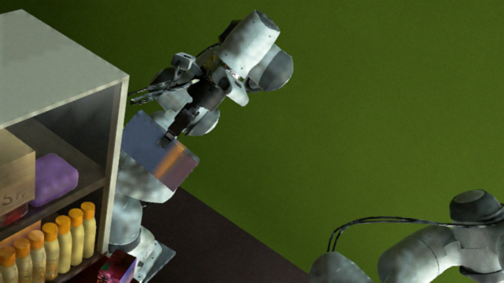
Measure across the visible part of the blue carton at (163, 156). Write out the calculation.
Actual span: about 17.0 cm
Endpoints: (126, 125), (187, 176)
Span in the image = sqrt((187 - 126)^2 + (176 - 125)^2) = 80 px
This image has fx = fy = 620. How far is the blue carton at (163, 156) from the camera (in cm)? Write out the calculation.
Distance = focal length * actual span / span in the image = 620 * 17.0 / 80 = 131.8 cm
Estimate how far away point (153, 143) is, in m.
1.339
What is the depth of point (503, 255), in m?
1.216
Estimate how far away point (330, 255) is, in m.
1.351
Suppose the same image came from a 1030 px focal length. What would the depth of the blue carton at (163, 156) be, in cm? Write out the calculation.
Distance = focal length * actual span / span in the image = 1030 * 17.0 / 80 = 218.9 cm
